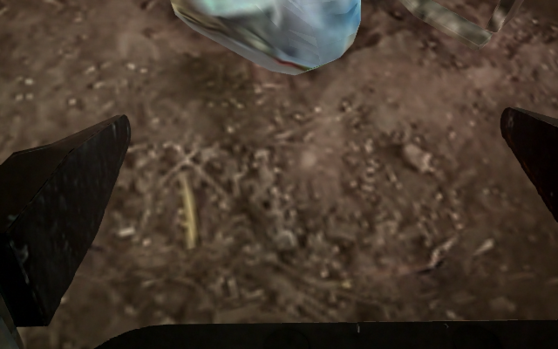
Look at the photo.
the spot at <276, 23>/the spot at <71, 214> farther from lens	spot at <276, 23>
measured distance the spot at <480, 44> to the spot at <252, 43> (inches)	4
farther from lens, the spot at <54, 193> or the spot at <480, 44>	spot at <480, 44>
